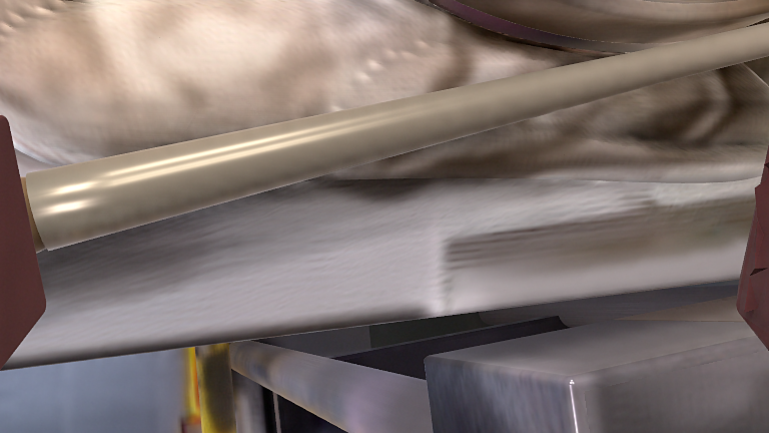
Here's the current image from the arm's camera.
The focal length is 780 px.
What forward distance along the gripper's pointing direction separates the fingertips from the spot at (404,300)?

4.1 inches

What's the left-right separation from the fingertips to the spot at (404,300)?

0.2 inches right

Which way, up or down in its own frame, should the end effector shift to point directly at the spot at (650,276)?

down

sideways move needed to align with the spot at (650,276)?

3.0 inches right

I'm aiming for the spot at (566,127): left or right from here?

right

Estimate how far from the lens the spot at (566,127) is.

8.4 inches

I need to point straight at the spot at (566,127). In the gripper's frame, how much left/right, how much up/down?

2.0 inches right, then 1.3 inches down

